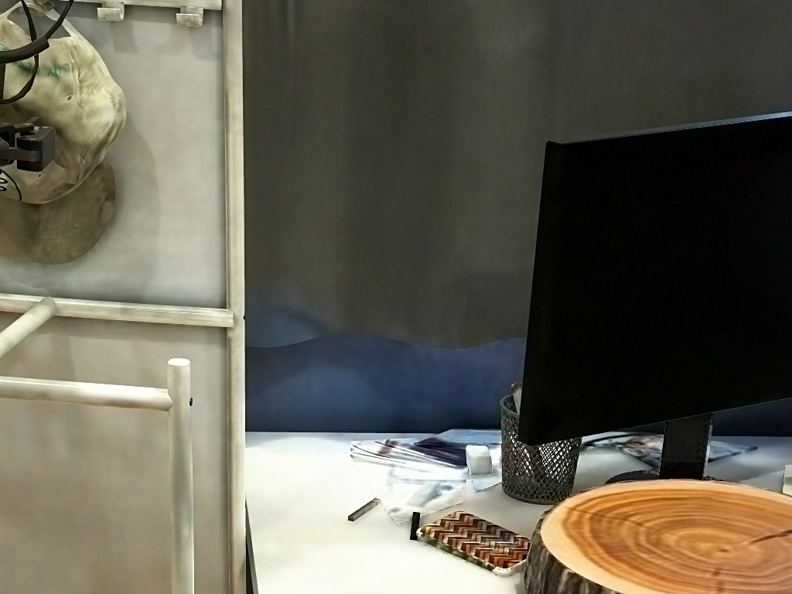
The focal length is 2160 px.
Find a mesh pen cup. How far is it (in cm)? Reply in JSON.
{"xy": [527, 489], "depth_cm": 236.6}
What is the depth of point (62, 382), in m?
1.854
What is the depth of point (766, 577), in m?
2.036
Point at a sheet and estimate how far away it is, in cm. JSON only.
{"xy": [407, 465], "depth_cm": 246.3}
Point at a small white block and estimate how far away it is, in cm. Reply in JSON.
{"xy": [476, 461], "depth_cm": 243.1}
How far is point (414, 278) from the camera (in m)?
2.425
